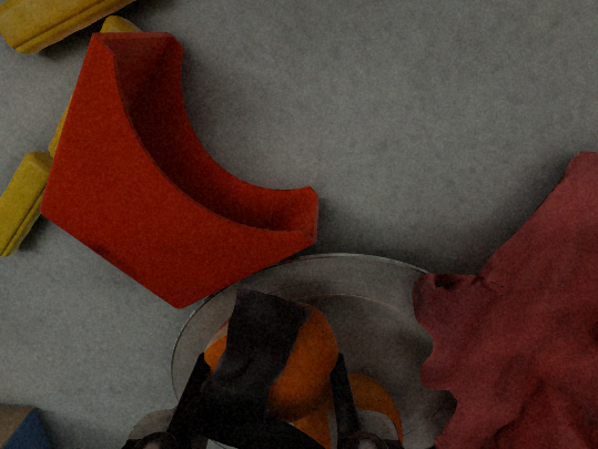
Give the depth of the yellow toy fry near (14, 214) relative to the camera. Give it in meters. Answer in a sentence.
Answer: Relative to the camera, the yellow toy fry near (14, 214) sits at a depth of 0.122 meters.
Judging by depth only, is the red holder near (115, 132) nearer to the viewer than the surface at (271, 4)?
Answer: Yes.
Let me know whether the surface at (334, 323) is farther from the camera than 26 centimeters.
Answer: No.
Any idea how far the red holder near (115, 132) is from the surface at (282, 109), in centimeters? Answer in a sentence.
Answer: The 3D distance between the red holder near (115, 132) and the surface at (282, 109) comes to 5.6 centimeters.
